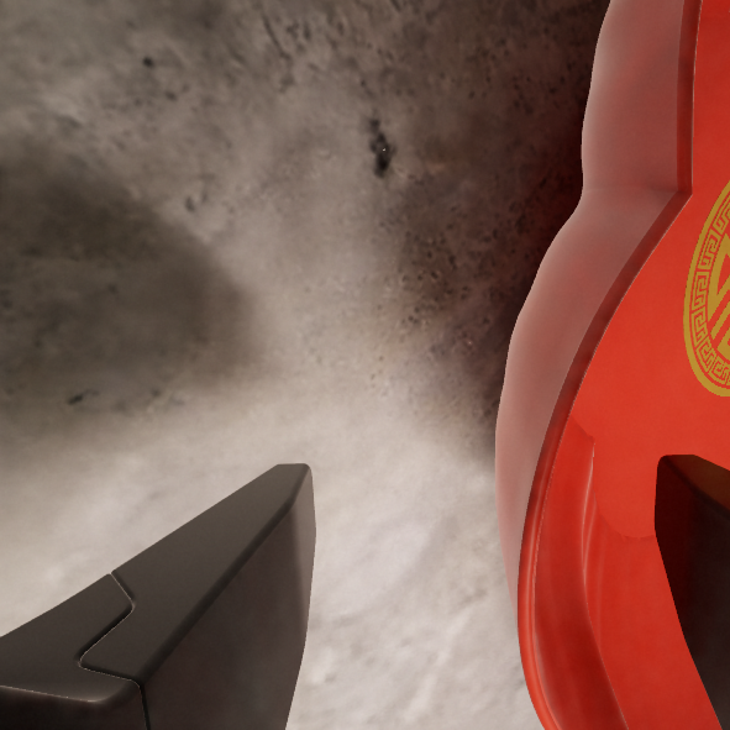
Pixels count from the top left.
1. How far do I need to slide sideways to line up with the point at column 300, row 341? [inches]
left by 1.0 inches
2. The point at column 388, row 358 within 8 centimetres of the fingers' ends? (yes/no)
yes
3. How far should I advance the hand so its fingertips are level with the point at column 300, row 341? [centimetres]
approx. 3.1 centimetres
